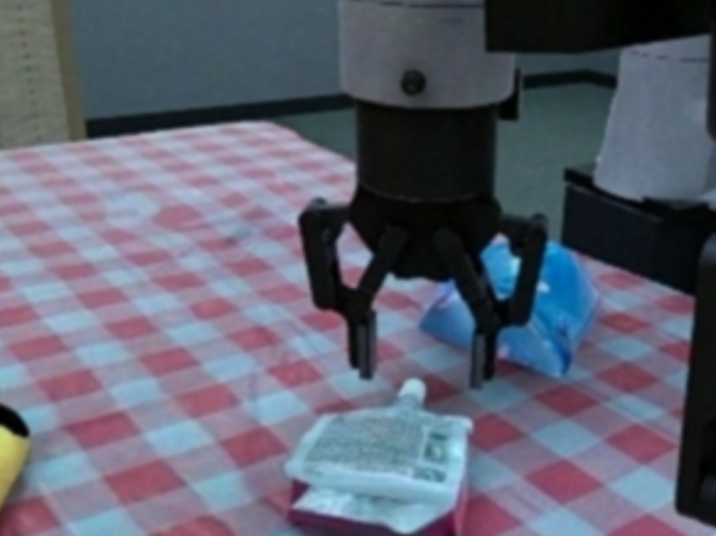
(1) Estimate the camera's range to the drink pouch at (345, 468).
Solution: It's 17.2 inches away.
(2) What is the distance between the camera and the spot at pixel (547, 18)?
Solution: Roughly 8.1 inches.
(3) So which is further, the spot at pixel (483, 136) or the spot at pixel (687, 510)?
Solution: That would be the spot at pixel (483, 136).
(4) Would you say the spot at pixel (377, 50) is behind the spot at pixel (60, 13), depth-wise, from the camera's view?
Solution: no
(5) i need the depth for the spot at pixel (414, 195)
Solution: I'd say 18.4 inches.
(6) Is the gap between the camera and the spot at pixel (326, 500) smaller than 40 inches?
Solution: yes
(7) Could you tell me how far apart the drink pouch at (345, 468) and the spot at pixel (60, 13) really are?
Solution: Just about 48.3 inches.
